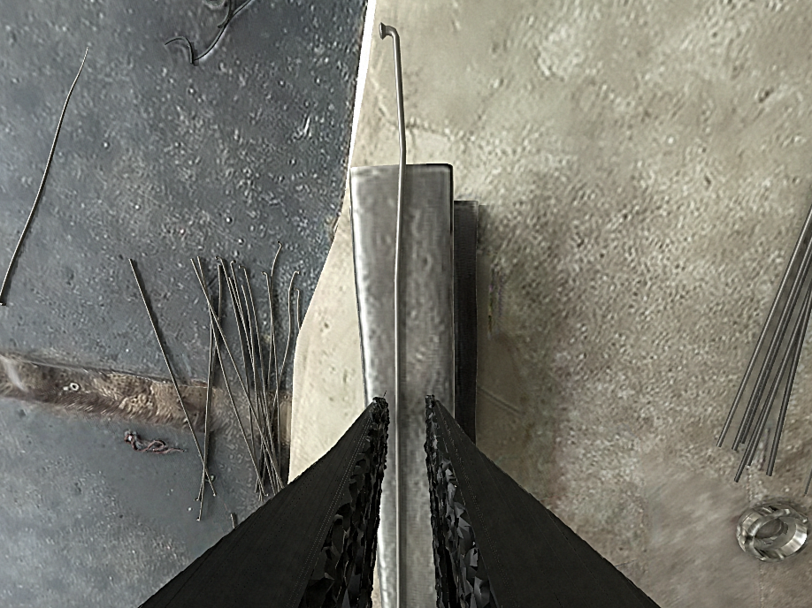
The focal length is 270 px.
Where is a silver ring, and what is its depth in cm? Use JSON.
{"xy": [788, 533], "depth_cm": 16.9}
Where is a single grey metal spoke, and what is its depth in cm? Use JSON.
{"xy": [397, 268], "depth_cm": 9.0}
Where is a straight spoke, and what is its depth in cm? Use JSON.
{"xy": [792, 376], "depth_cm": 14.8}
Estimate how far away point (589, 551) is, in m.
0.035
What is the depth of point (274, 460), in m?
0.295
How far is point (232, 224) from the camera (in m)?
0.252
